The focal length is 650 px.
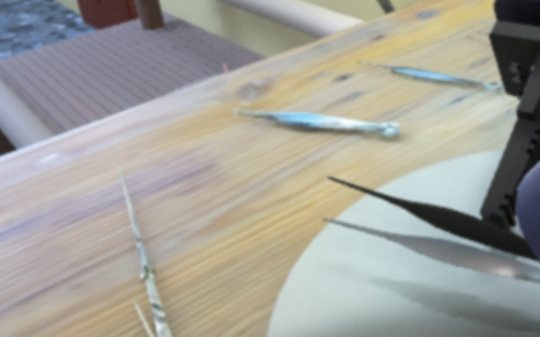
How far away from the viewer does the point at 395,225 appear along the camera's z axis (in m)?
0.232

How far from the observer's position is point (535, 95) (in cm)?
21.1

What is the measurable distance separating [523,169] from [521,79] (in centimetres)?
4.9

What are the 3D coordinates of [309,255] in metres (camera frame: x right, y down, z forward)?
(0.014, 0.030, 0.226)

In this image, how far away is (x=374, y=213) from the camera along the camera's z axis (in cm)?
24.1

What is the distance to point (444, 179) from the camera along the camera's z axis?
252 mm

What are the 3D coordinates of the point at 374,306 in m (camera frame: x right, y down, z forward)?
(0.032, 0.043, 0.200)

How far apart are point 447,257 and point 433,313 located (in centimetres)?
1.7

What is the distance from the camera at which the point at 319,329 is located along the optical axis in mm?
196

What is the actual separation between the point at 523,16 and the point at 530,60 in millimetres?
17

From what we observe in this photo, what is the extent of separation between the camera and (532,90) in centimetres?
21.2

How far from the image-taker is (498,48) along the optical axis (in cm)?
23.0

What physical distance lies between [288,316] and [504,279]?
0.069m

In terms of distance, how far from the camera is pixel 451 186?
24.7 cm

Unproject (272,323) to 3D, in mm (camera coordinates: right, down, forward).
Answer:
(1, 47, 201)

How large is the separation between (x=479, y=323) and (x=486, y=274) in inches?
0.86

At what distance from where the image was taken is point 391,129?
1.109ft
